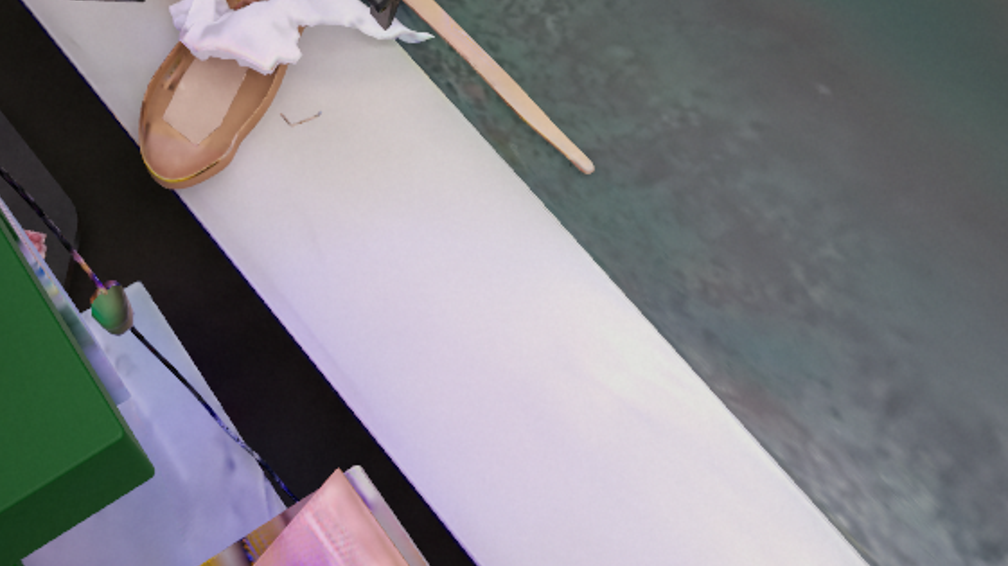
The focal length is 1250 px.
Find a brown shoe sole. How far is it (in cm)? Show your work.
Position in the image: (198, 105)
Opposite edges: (152, 76), (245, 138)
Apparent size = √((245 - 152)² + (138 - 76)²) = 112 px
Actual size ≈ 10.0 cm
Distance from the camera = focal length × actual size / apparent size = 1250 × 10.0 / 112 = 111.6 cm
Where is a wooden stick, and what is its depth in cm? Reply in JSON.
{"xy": [444, 26], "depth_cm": 122.3}
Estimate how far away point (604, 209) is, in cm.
116.4
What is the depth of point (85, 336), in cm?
96.8
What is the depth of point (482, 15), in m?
1.238
